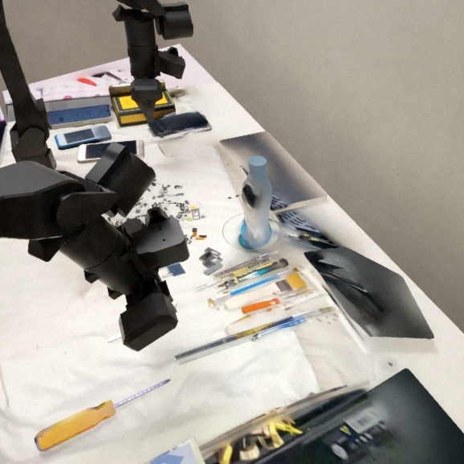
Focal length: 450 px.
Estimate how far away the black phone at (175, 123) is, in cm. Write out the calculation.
True size ≈ 14.1 cm
Endpoints: (151, 129), (204, 117)
Size in pixels = sqrt((204 - 151)^2 + (129 - 117)^2) = 54 px
Depth = focal length * true size / size in pixels = 450 * 14.1 / 54 = 117.5 cm
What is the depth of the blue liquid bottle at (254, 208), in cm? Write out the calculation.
True size ≈ 4.7 cm
Endpoints: (243, 208), (269, 208)
Size in pixels = 269 - 243 = 26 px
Depth = focal length * true size / size in pixels = 450 * 4.7 / 26 = 81.3 cm
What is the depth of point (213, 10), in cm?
167.5
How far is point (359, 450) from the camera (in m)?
0.578
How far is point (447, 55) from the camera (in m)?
0.805
